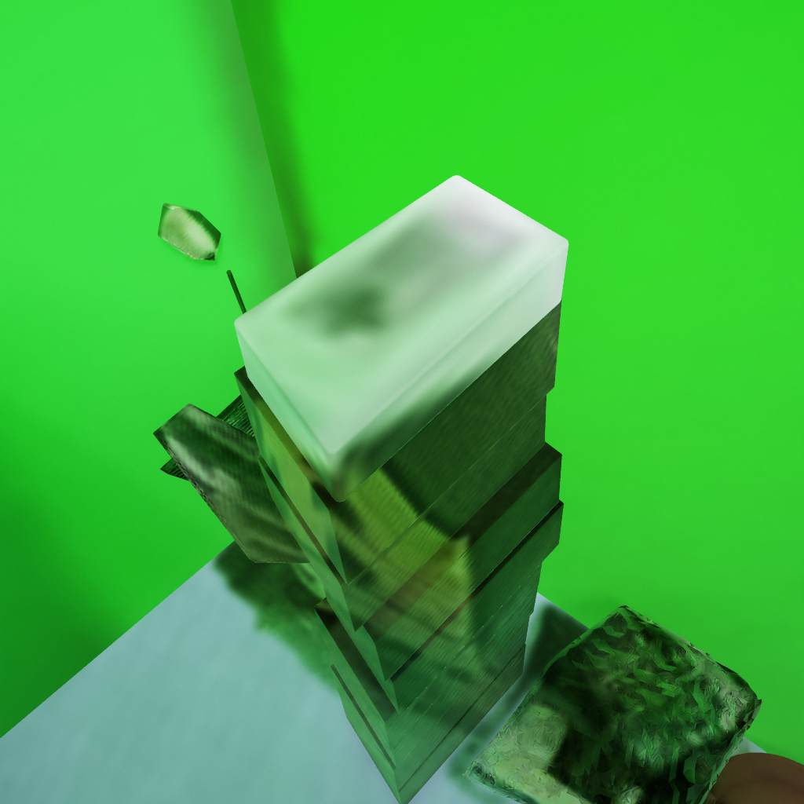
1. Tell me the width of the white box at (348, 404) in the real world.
10.6 centimetres
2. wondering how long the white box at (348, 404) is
18.1 centimetres
